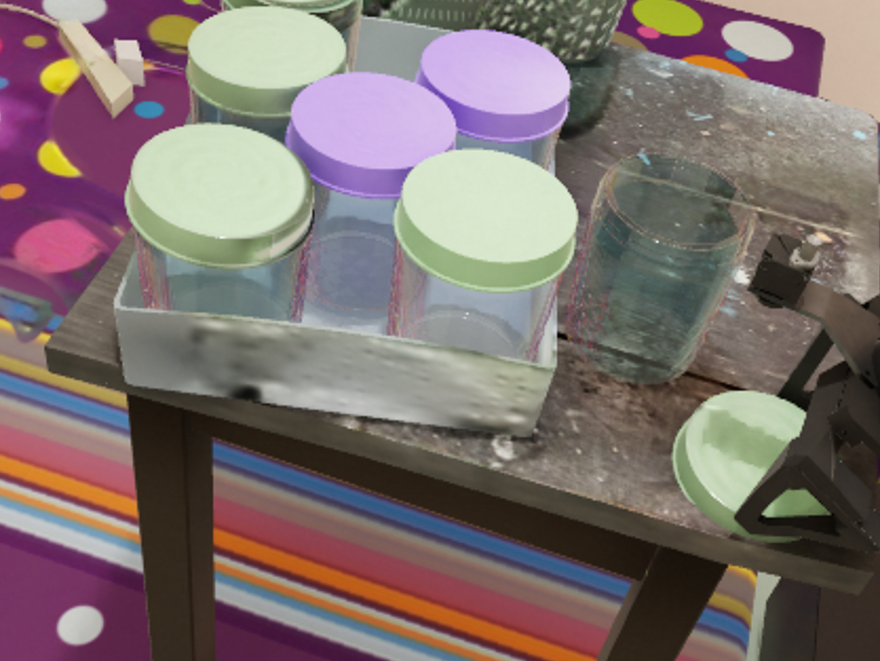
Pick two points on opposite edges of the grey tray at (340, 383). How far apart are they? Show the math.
Real size: about 23.2 cm
Edge pixels: (116, 319), (554, 368)
Apparent size = sqrt((554 - 116)^2 + (368 - 319)^2) = 441 px
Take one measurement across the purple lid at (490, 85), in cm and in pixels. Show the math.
Real size: about 9.3 cm
Edge pixels: (416, 75), (567, 97)
Apparent size = sqrt((567 - 416)^2 + (97 - 75)^2) = 153 px
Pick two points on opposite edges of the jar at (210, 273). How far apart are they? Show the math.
Real size: about 8.8 cm
Edge pixels: (139, 272), (308, 276)
Apparent size = sqrt((308 - 139)^2 + (276 - 272)^2) = 169 px
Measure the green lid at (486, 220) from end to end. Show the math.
Real size: about 9.3 cm
Edge pixels: (394, 209), (573, 232)
Apparent size = sqrt((573 - 394)^2 + (232 - 209)^2) = 180 px
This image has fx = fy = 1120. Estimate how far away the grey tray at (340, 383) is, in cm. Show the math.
Depth = focal length * real size / apparent size = 1120 * 23.2 / 441 = 58.9 cm
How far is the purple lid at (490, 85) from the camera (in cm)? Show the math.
Depth = focal length * real size / apparent size = 1120 * 9.3 / 153 = 68.1 cm
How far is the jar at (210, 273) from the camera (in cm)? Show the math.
Depth = focal length * real size / apparent size = 1120 * 8.8 / 169 = 58.3 cm
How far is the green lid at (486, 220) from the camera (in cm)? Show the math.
Depth = focal length * real size / apparent size = 1120 * 9.3 / 180 = 57.9 cm
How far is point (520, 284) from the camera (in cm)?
56.4
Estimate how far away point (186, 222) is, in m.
0.547
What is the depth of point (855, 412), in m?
0.533
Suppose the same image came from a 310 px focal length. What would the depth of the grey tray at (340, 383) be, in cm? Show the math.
Depth = focal length * real size / apparent size = 310 * 23.2 / 441 = 16.3 cm
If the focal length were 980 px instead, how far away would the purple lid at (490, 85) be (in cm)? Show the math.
Depth = focal length * real size / apparent size = 980 * 9.3 / 153 = 59.6 cm
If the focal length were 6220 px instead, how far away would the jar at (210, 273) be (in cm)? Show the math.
Depth = focal length * real size / apparent size = 6220 * 8.8 / 169 = 323.9 cm
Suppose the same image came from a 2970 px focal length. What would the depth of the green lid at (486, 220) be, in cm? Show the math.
Depth = focal length * real size / apparent size = 2970 * 9.3 / 180 = 153.5 cm
